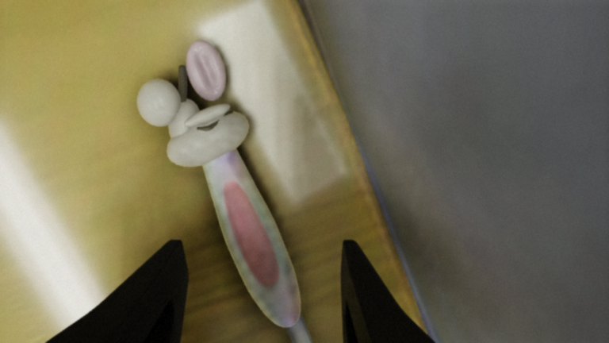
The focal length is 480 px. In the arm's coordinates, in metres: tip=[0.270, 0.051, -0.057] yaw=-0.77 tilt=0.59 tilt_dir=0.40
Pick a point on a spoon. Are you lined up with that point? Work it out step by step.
Spoon: pixel (271, 290)
Going straight down, the gripper lands at: (245, 230)
Error right in the image ≈ 0.008 m
Error up in the image ≈ -0.021 m
Image right, in the arm's axes = (cos(yaw), sin(yaw)) = (cos(-0.77), sin(-0.77)) = (0.718, -0.696)
Image up, in the arm's axes = (-sin(yaw), cos(yaw)) = (0.696, 0.718)
Move = error right × image right + error up × image up = 0.008 × (0.718, -0.696) + (-0.021) × (0.696, 0.718) = (-0.009, -0.021) m
Goal = tip + move = (0.270, 0.051) + (-0.009, -0.021) = (0.261, 0.030) m
Distance to move = √((-0.009)² + (-0.021)²) = 0.023 m
Lined up (within 0.02 m)? 0.023 ≥ 0.02, so no
